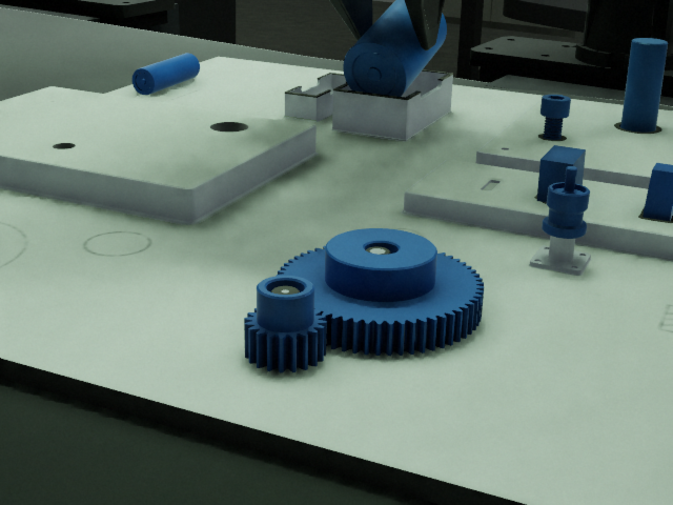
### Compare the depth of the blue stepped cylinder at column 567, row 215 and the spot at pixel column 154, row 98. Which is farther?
spot at pixel column 154, row 98

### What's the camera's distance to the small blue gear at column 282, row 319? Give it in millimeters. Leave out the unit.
270

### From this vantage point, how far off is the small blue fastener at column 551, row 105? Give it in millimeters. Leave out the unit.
453

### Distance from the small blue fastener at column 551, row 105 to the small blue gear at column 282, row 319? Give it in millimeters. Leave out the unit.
229

